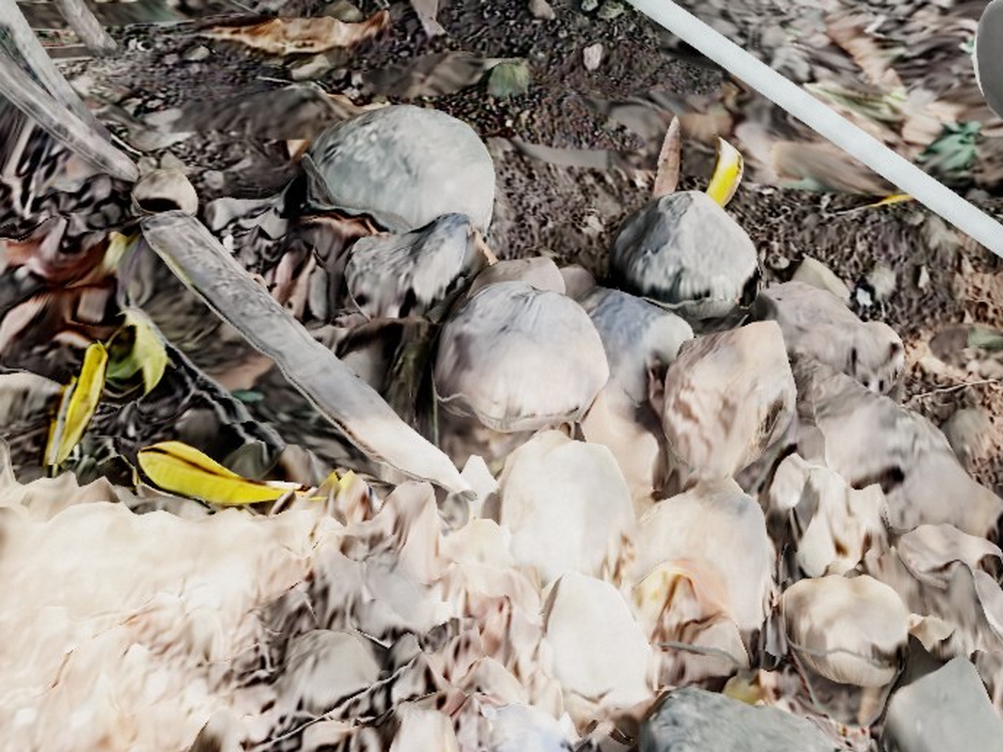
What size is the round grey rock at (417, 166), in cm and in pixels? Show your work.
Actual size ≈ 18.7 cm
Opposite edges: (301, 153), (493, 176)
Apparent size = √((493 - 301)² + (176 - 153)²) = 193 px
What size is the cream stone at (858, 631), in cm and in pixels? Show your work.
Actual size ≈ 10.3 cm
Opposite edges: (784, 631), (906, 631)
Apparent size = 906 - 784 = 122 px
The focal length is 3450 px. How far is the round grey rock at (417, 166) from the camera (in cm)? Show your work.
Depth = focal length × actual size / apparent size = 3450 × 18.7 / 193 = 334.3 cm
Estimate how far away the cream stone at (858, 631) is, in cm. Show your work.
Depth = focal length × actual size / apparent size = 3450 × 10.3 / 122 = 291.3 cm
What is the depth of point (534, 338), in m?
3.004
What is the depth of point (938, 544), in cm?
300.3
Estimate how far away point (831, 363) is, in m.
3.113
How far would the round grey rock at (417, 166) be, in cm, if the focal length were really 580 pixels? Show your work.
Depth = focal length × actual size / apparent size = 580 × 18.7 / 193 = 56.2 cm
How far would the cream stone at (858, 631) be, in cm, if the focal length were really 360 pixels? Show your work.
Depth = focal length × actual size / apparent size = 360 × 10.3 / 122 = 30.4 cm
